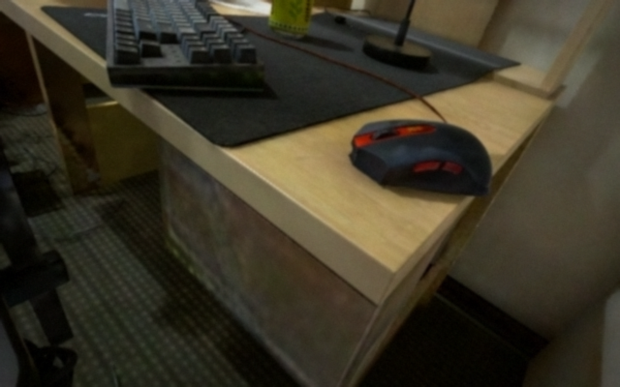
How far is the black desk mat near x=312, y=99 from where the picture was taken? A rough figure will do.
~0.35 metres
Please tell me the depth of the black computer mouse near x=393, y=143 as seen from the camera. A rough figure will do.
~0.24 metres
How much further from the camera does the desk lamp near x=382, y=51 appear to be than the point at x=152, y=104? A rough figure will do.
~0.25 metres
